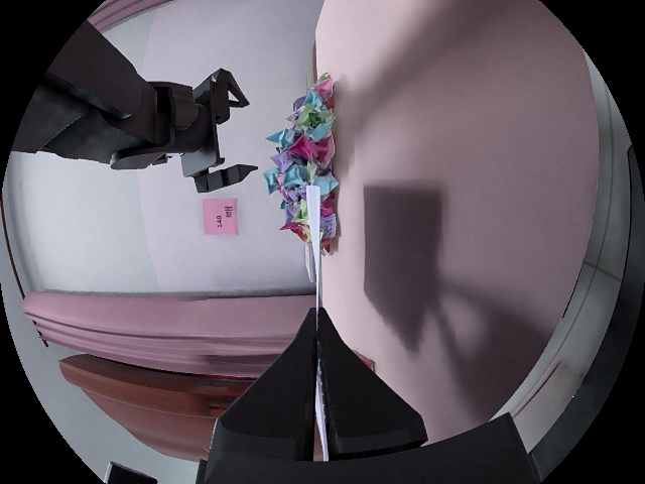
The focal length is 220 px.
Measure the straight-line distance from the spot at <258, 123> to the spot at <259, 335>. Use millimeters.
About 738 mm.
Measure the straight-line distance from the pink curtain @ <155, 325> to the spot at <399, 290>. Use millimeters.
About 829 mm.
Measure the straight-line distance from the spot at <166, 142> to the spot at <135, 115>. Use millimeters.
About 47 mm.
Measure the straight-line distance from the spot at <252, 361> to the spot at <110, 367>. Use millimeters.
About 769 mm.
